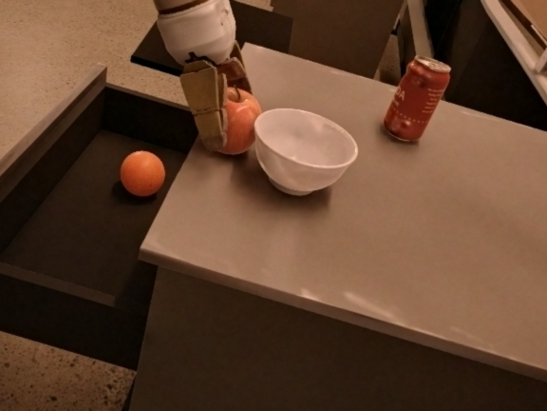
> Find the distance between the red soda can at [427, 73] and the spot at pixel [28, 375]. Give it in millimetres.
1161
> What's the depth to the spot at pixel [28, 375] in millimetres?
1421
> What is the distance between the camera and the white bowl at [286, 141] in millimetres?
775
> What depth does the camera see the orange at [140, 174] at in millimetres?
982
> What depth would a depth sensor at the camera report for the red soda can at [427, 73] in millimetres?
858
> Is the spot at pixel [160, 182] more distant from the camera than 2000 millimeters?
No.
> Compute the depth of the spot at pixel [321, 200] in camera coordinates. Give it in millimetres.
742
